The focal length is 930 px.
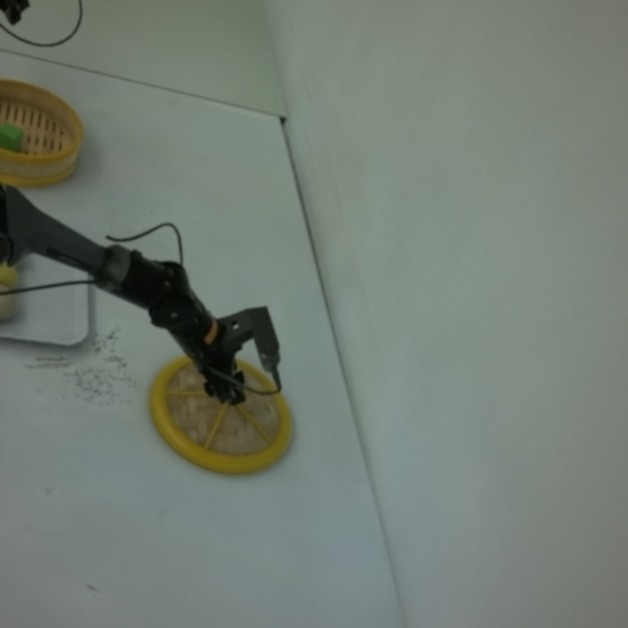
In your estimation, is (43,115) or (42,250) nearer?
(42,250)

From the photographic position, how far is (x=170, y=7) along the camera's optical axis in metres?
2.16

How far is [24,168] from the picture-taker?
4.929ft

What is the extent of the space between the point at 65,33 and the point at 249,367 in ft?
3.03

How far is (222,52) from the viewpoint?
2114mm

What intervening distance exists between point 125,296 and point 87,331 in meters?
0.28

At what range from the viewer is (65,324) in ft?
4.43

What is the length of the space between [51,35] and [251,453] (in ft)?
3.46

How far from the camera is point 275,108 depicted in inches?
80.25

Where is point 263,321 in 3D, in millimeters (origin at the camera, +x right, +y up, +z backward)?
(-65, -10, -1211)

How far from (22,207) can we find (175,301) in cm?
21.0

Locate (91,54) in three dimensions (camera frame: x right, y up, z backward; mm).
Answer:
(-455, 530, -1897)

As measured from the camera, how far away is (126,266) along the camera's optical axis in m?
1.06

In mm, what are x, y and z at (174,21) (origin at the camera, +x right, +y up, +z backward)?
(-319, 668, -2126)

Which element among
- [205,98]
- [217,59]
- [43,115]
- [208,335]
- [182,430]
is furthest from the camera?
[217,59]

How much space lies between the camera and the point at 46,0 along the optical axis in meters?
1.97

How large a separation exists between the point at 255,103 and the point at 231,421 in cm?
93.0

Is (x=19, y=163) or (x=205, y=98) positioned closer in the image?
(x=19, y=163)

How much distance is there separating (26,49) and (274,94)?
540mm

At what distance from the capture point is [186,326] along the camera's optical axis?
1144mm

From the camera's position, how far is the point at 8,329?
4.277 ft

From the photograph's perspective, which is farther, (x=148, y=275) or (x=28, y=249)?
(x=148, y=275)

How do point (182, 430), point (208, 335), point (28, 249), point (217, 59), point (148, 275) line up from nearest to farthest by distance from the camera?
1. point (28, 249)
2. point (148, 275)
3. point (208, 335)
4. point (182, 430)
5. point (217, 59)
